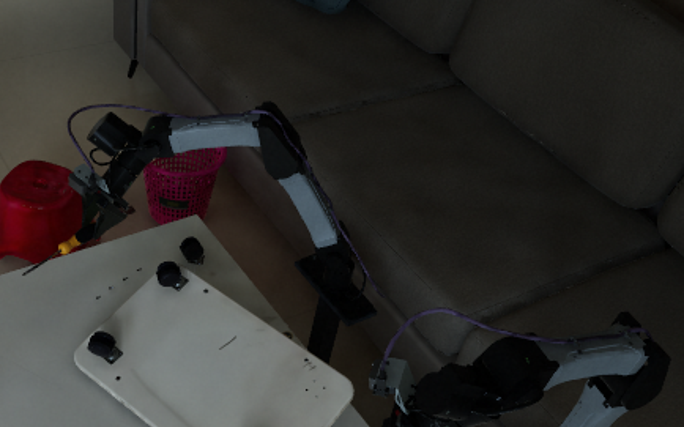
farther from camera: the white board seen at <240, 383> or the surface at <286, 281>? From the camera's viewpoint, the farther of the white board seen at <240, 383> and the surface at <286, 281> is the surface at <286, 281>.
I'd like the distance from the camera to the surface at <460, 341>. The distance between the lens and the surface at <460, 341> is 1.94 metres.
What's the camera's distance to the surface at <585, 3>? Relative to the camera, the surface at <585, 3> sits at a depth of 2.27 metres.
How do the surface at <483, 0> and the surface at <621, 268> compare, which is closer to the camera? In this photo, of the surface at <483, 0> and the surface at <621, 268>, the one closer to the camera is the surface at <621, 268>.
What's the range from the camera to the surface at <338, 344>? The camera depth at the surface at <338, 344> is 2.36 metres.
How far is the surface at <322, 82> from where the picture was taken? The distance between the lens and the surface at <322, 82> is 2.55 metres.
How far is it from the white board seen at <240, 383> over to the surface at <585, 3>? The vector from the white board seen at <240, 383> to the surface at <585, 3> has a length of 1.37 metres.
